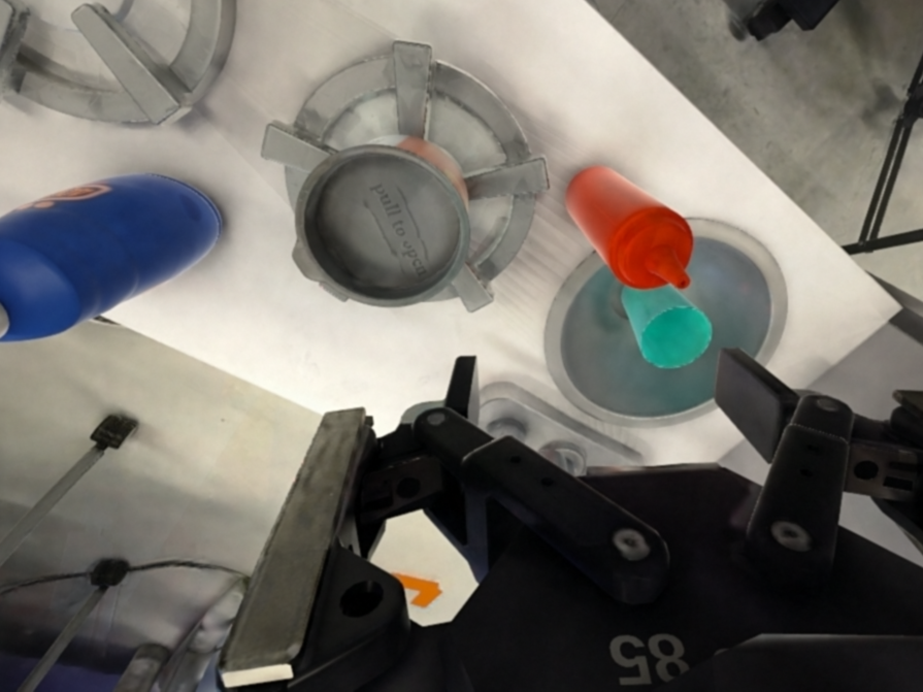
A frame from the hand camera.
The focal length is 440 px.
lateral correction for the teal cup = Right by 7 cm
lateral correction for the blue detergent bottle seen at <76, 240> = Left by 20 cm
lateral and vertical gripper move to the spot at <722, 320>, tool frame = Right by 13 cm and down by 4 cm
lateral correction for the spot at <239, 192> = Left by 18 cm
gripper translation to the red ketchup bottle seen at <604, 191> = Right by 1 cm, up by 6 cm and forward by 6 cm
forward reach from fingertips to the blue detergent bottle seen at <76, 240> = 2 cm
